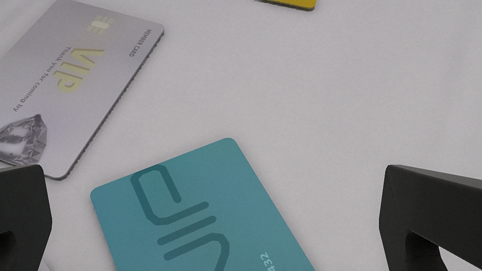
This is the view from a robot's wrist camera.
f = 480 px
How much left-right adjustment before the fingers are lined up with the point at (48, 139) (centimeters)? Left: 6.5 centimeters
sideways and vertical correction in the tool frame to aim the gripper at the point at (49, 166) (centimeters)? Left: 6.2 centimeters, down: 2.7 centimeters
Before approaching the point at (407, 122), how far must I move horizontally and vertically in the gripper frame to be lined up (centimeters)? Right: 7.1 centimeters, down: 2.1 centimeters
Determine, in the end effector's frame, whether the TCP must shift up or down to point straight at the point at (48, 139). Down
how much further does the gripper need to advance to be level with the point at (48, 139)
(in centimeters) 7.7 centimeters
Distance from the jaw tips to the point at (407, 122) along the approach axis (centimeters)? 9.3 centimeters
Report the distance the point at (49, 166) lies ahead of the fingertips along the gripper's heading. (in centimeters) 6.7 centimeters
